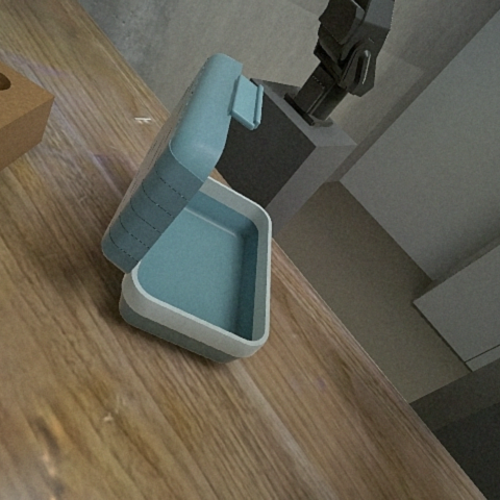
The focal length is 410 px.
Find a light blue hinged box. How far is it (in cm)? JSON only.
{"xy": [218, 232], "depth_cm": 28.5}
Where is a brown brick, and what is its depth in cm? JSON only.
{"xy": [6, 114], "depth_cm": 20.1}
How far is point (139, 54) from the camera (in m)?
1.012
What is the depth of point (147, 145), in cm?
31.5
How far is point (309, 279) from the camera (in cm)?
193.3
